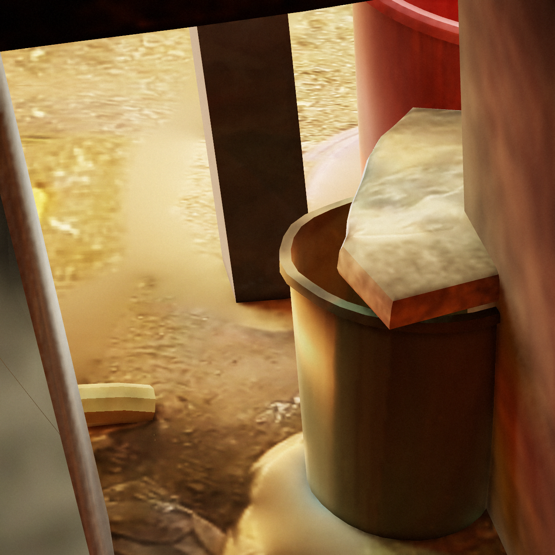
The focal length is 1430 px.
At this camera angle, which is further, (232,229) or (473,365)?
(232,229)

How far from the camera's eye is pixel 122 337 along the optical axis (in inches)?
74.75

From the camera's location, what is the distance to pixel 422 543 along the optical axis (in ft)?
5.294

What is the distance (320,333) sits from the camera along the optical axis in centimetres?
150.6

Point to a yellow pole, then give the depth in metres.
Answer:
[123,407], 1.745 metres

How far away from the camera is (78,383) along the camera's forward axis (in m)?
1.816

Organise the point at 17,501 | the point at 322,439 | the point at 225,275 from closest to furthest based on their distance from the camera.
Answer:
the point at 17,501 < the point at 322,439 < the point at 225,275

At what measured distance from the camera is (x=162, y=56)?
2663 millimetres

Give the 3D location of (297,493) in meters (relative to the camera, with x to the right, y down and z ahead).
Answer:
(0.024, 0.252, 1.670)

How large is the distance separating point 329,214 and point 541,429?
1.256ft

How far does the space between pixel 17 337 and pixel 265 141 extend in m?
0.898

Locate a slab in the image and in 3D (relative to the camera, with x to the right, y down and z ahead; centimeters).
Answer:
[413,255], at (13.5, -2.2, 142.1)

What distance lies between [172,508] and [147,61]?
3.954 feet

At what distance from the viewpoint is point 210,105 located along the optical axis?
1.805 meters

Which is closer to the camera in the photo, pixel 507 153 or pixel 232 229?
pixel 507 153

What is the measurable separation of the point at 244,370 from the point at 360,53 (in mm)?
449

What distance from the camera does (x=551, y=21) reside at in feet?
3.623

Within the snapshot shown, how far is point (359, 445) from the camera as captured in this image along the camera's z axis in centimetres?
155.0

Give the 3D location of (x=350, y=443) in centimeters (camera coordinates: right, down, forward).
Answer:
(7.9, 18.1, 155.7)
